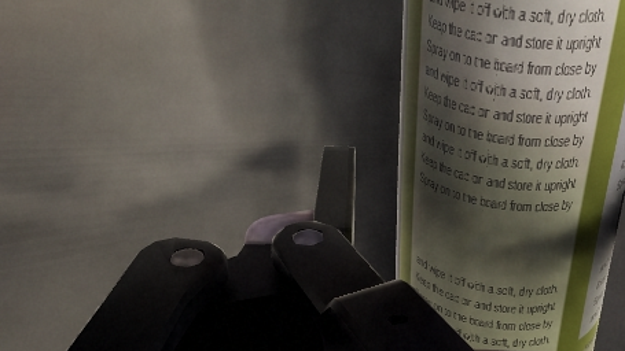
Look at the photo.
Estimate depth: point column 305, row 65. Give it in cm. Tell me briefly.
Point column 305, row 65 sits about 18.0 cm away.
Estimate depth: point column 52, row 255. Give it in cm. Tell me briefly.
Estimated at 16.6 cm.
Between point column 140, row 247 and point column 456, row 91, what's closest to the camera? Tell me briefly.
Point column 456, row 91 is closer.
